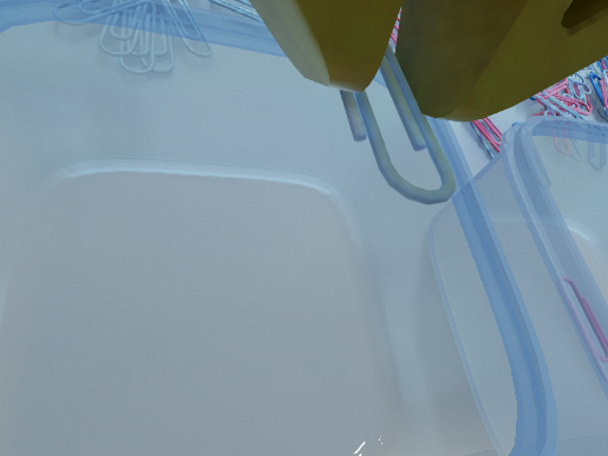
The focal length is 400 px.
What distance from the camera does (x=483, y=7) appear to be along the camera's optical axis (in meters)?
0.03

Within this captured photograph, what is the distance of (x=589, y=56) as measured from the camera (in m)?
0.03

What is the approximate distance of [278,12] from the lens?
0.103ft

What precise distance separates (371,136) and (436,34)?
0.043 feet

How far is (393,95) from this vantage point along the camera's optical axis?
40mm

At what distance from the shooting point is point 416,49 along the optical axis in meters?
0.04

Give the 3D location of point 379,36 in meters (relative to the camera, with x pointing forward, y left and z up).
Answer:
(0.027, -0.005, 0.014)

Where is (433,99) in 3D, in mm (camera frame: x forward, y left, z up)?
(37, -12, 13)

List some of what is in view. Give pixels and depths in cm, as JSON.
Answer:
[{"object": "paperclip", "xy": [412, 115], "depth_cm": 3.8}]

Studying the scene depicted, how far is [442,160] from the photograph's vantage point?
0.112ft

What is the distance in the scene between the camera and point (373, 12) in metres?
0.03

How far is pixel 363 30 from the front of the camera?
2.7cm
